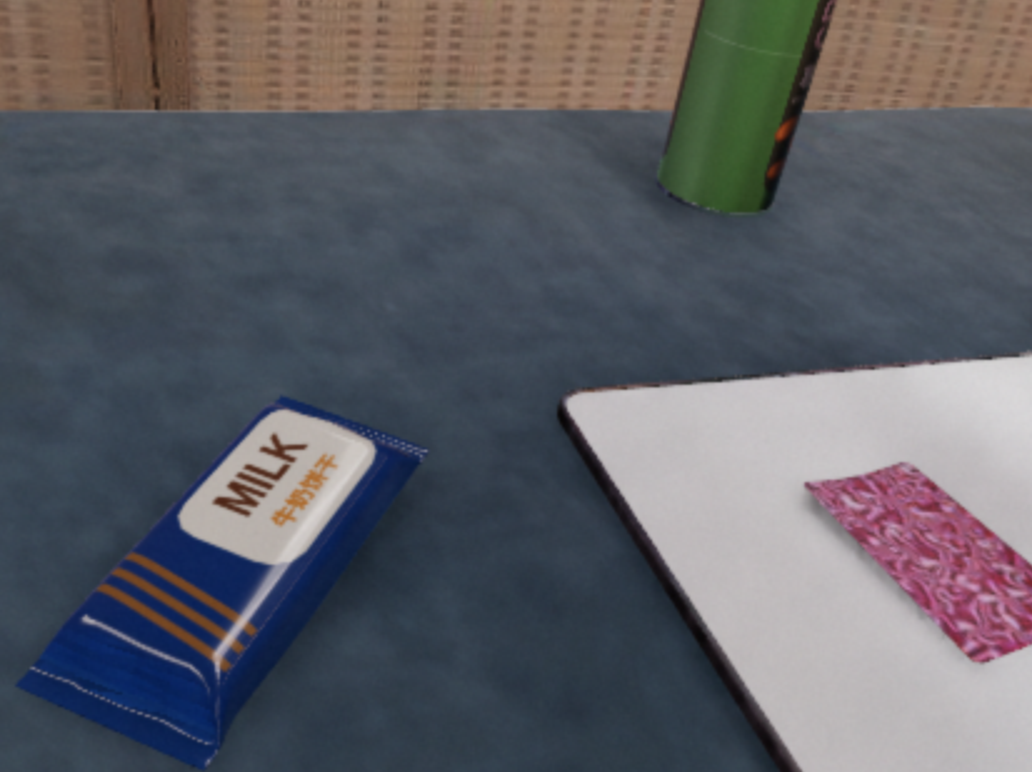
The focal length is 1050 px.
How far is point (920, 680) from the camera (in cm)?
31.7
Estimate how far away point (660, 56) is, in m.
0.95
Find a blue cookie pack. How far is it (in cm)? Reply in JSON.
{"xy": [166, 638], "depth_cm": 26.7}
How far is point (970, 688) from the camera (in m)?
0.32
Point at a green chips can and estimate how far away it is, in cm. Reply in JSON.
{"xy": [763, 73], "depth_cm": 54.7}
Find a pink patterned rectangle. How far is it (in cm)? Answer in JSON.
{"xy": [950, 588], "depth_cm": 35.2}
